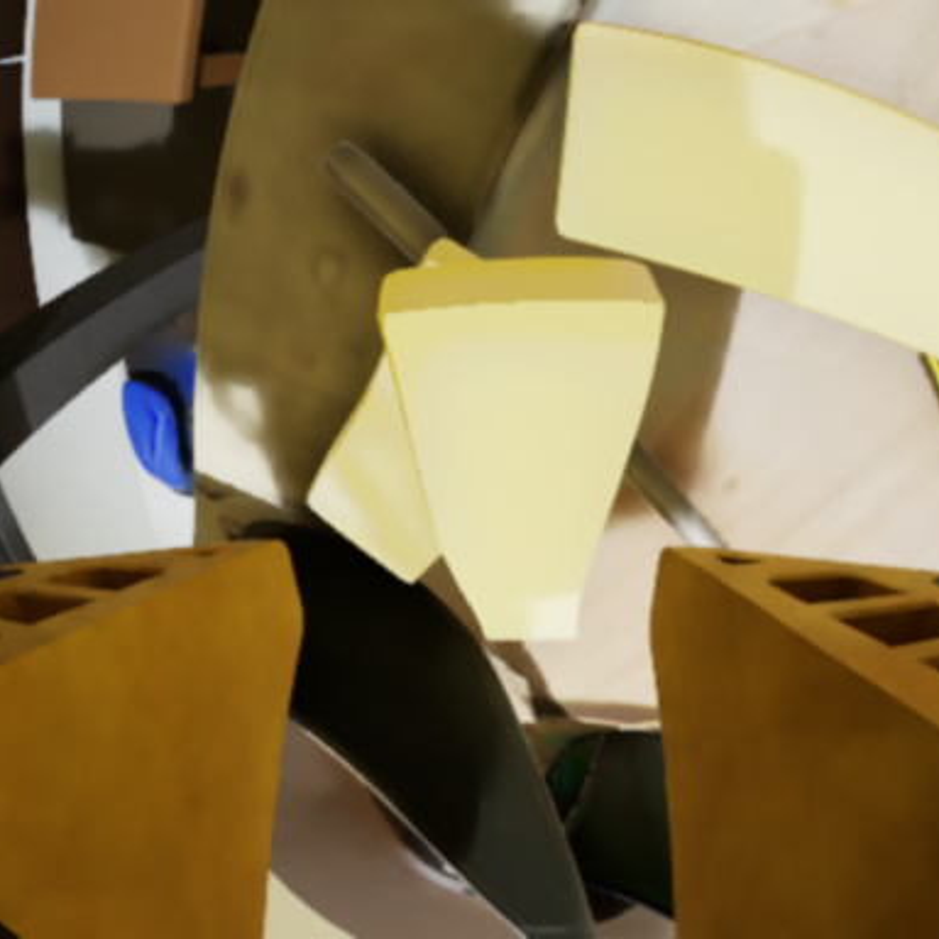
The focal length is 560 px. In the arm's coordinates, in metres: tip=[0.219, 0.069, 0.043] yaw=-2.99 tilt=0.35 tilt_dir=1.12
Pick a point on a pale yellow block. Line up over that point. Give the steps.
Pale yellow block: pixel (492, 441)
Where the gripper would land: (502, 497)
Offset right in the image ≈ 0.000 m
Offset up in the image ≈ 0.013 m
Image right, in the arm's axes = (cos(yaw), sin(yaw)) = (cos(-2.99), sin(-2.99)) = (-0.989, -0.151)
Image up, in the arm's axes = (-sin(yaw), cos(yaw)) = (0.151, -0.989)
Move = offset right × image right + offset up × image up = 0.000 × (-0.989, -0.151) + 0.013 × (0.151, -0.989) = (0.002, -0.013) m
Goal = tip + move = (0.219, 0.069) + (0.002, -0.013) = (0.221, 0.056) m
Length of the move = √(0.002² + (-0.013)²) = 0.013 m
Lined up already (within 0.02 m)? 0.013 < 0.02, so yes
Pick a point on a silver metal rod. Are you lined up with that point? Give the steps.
Silver metal rod: pixel (385, 196)
Where the gripper would land: (502, 497)
Offset right in the image ≈ -0.022 m
Offset up in the image ≈ 0.042 m
Image right, in the arm's axes = (cos(yaw), sin(yaw)) = (cos(-2.99), sin(-2.99)) = (-0.989, -0.151)
Image up, in the arm's axes = (-sin(yaw), cos(yaw)) = (0.151, -0.989)
Move = offset right × image right + offset up × image up = -0.022 × (-0.989, -0.151) + 0.042 × (0.151, -0.989) = (0.028, -0.038) m
Goal = tip + move = (0.219, 0.069) + (0.028, -0.038) = (0.247, 0.031) m
Length of the move = √(0.028² + (-0.038)²) = 0.047 m
Lined up (within 0.02 m)? 0.047 ≥ 0.02, so no
